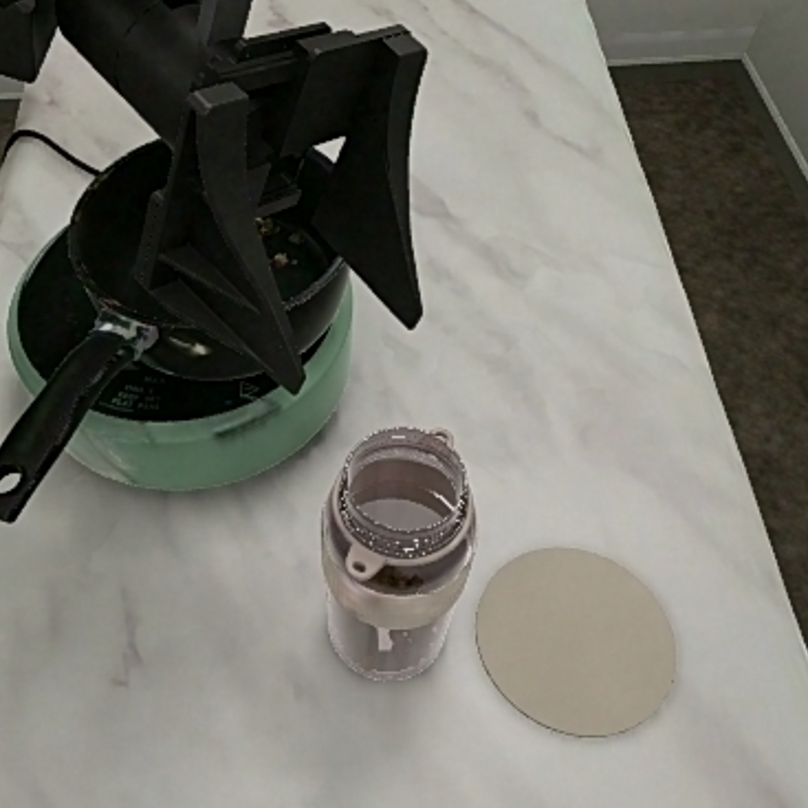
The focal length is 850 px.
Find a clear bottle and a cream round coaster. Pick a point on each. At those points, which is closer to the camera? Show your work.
Clear bottle: at (384, 564), depth: about 40.6 cm
Cream round coaster: at (529, 635), depth: about 55.5 cm
Compare the depths: 40.6 < 55.5
Closer: clear bottle
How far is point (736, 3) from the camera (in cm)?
188.5
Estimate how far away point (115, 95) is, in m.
0.916
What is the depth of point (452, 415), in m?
0.660
